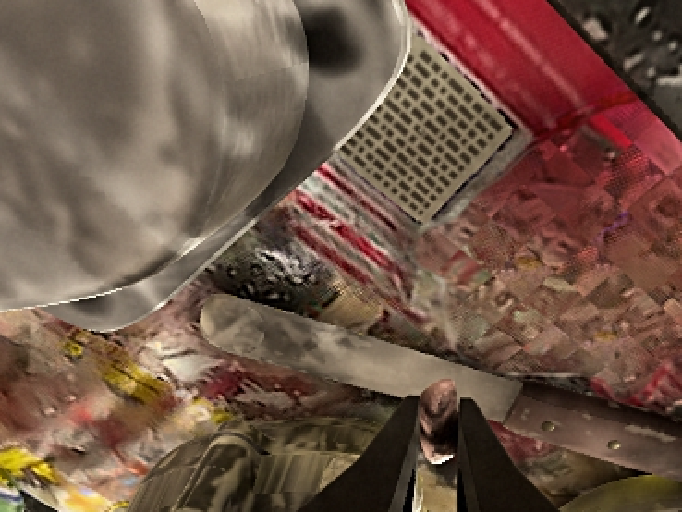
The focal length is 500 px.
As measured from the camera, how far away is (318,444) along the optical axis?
0.602ft

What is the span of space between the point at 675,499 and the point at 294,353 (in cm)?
15.3

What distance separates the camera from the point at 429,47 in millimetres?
135

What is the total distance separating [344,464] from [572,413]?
81mm

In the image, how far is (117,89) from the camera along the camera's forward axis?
76 mm

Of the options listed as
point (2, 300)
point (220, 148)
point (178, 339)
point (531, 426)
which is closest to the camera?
point (220, 148)

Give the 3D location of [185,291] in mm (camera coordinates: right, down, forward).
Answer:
(-52, 13, 188)

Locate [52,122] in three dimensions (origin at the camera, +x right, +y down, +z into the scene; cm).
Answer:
(-3.8, -1.8, 8.0)

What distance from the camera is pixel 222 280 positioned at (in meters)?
0.18

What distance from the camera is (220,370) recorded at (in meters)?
0.20

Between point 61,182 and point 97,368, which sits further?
point 97,368

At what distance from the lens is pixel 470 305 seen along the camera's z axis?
167mm

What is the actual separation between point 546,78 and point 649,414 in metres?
0.12

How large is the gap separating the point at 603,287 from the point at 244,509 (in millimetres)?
139

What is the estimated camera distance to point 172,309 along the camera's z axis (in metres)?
0.19

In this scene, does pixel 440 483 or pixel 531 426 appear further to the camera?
pixel 440 483

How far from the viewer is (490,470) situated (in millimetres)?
73
